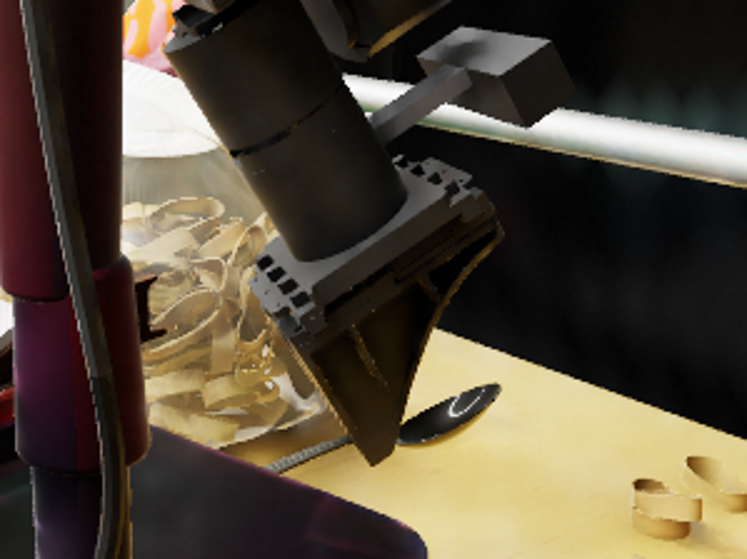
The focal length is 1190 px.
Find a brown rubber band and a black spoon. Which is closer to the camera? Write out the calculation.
Brown rubber band: at (693, 462), depth: about 71.7 cm
Black spoon: at (438, 422), depth: about 55.6 cm
Comparison: 55.6 < 71.7
Answer: black spoon
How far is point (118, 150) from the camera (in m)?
0.190
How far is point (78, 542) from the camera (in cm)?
20.4
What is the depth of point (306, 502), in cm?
38.1
